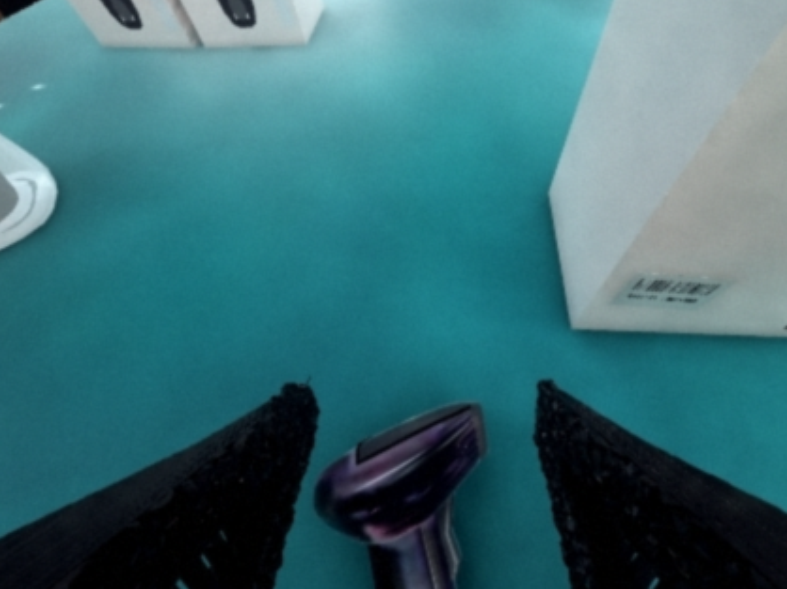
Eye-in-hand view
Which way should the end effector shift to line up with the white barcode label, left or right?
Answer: right
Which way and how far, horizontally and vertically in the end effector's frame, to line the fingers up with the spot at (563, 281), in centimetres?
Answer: 11.0 to the right and 3.2 down
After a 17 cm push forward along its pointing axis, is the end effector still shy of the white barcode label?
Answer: no
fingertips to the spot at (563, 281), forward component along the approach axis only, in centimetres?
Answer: 16.7
